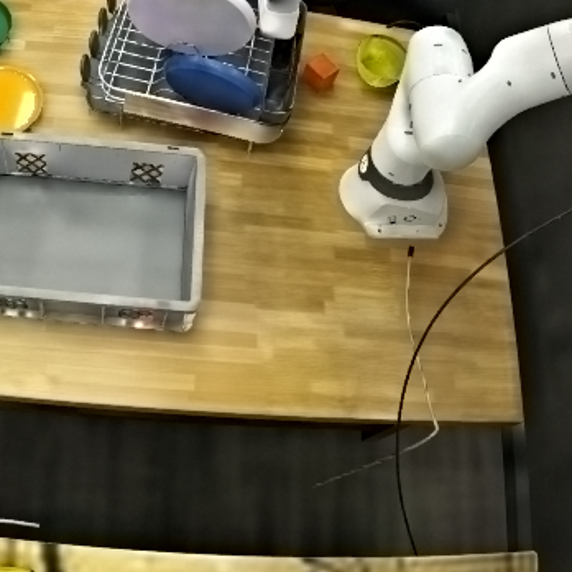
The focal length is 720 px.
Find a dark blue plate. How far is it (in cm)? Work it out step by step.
Position in the image: (217, 92)
Edge pixels: (164, 68), (261, 100)
Size in pixels = sqrt((261 - 164)^2 + (100 - 68)^2) = 102 px
Real size: about 17.8 cm
Depth = focal length * real size / size in pixels = 720 * 17.8 / 102 = 125.6 cm
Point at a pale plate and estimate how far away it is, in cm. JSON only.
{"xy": [211, 30], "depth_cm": 127.7}
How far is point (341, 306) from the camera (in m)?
1.266
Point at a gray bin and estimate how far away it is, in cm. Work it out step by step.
Position in the image: (84, 229)
Edge pixels: (69, 321), (86, 138)
Size in pixels = sqrt((86 - 69)^2 + (321 - 138)^2) = 184 px
Real size: about 30.8 cm
Depth = focal length * real size / size in pixels = 720 * 30.8 / 184 = 120.5 cm
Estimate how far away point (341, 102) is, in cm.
144.2
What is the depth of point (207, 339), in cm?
120.8
